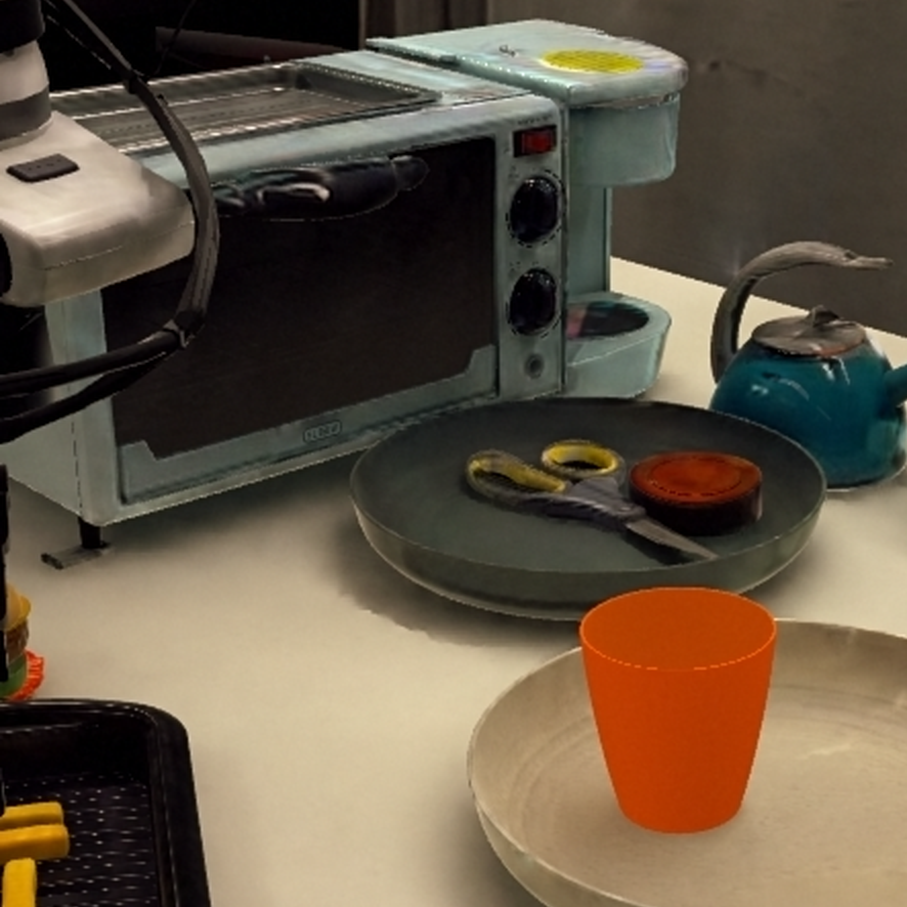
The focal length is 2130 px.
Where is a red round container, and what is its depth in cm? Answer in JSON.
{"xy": [693, 478], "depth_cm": 115.2}
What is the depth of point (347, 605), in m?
1.057
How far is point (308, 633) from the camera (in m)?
1.026
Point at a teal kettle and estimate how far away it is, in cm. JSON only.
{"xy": [762, 390], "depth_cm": 120.6}
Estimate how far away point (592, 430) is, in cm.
123.5
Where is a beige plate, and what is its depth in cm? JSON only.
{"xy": [860, 852], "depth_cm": 84.0}
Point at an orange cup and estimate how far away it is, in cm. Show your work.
Position in the image: (705, 711)
Edge pixels: (677, 588), (677, 833)
Apparent size = 833 − 588 = 245 px
True size ≈ 10.1 cm
Distance = focal length × true size ÷ apparent size = 2130 × 10.1 ÷ 245 = 87.8 cm
